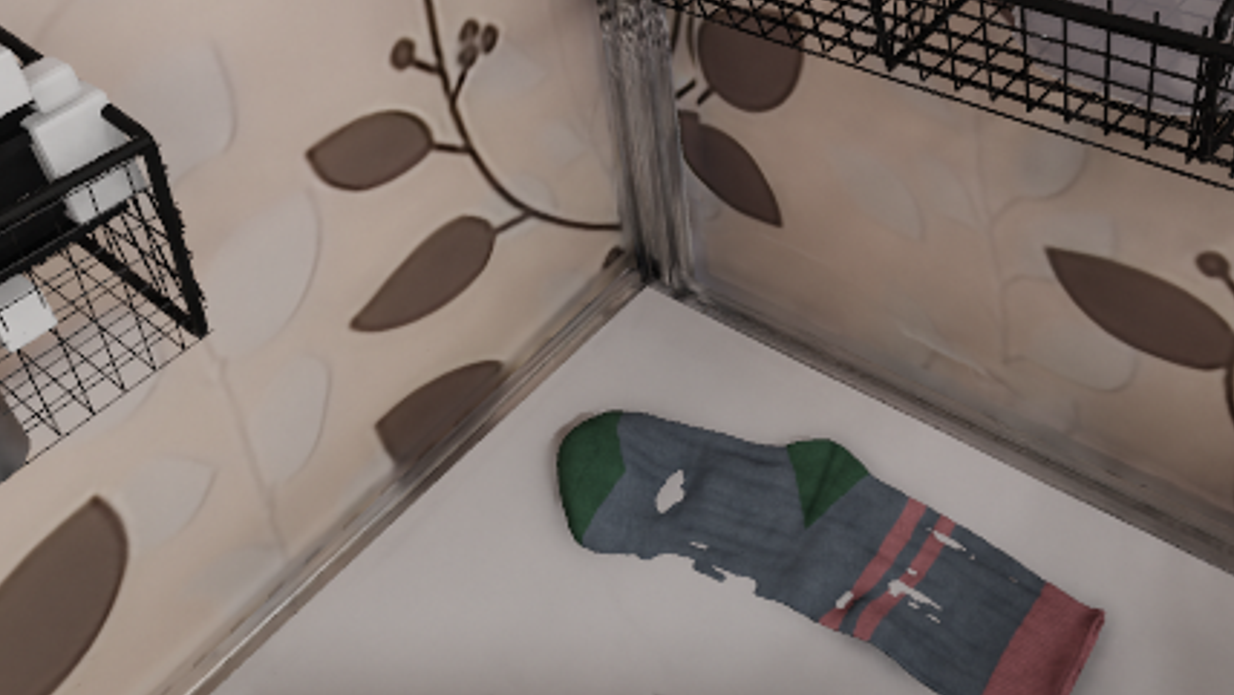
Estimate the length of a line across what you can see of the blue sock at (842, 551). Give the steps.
Real size ≈ 29.6 cm
Endpoints: (568, 434), (1087, 657)
Apparent size = sqrt((1087 - 568)^2 + (657 - 434)^2) = 565 px
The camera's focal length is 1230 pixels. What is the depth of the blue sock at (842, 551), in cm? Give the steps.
Depth = focal length * real size / apparent size = 1230 * 29.6 / 565 = 64.4 cm
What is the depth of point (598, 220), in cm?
84.3
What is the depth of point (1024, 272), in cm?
71.6
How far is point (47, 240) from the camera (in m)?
0.338
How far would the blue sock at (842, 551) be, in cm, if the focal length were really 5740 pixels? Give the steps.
Depth = focal length * real size / apparent size = 5740 * 29.6 / 565 = 300.7 cm
